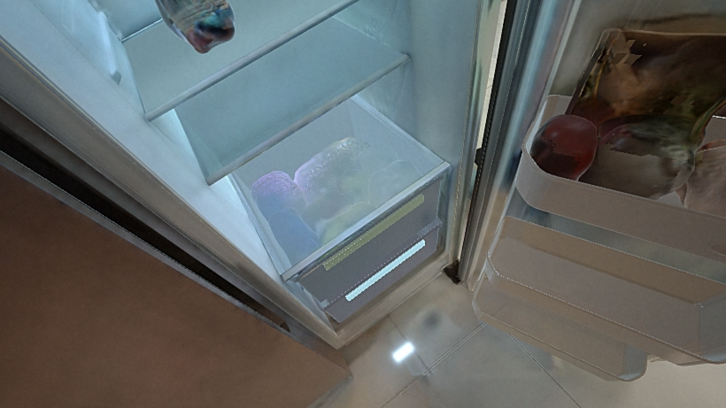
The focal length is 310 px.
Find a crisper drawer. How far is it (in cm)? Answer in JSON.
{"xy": [368, 253], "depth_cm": 79.3}
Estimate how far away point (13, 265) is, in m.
0.23
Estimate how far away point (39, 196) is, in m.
0.21
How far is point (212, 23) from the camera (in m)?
0.46
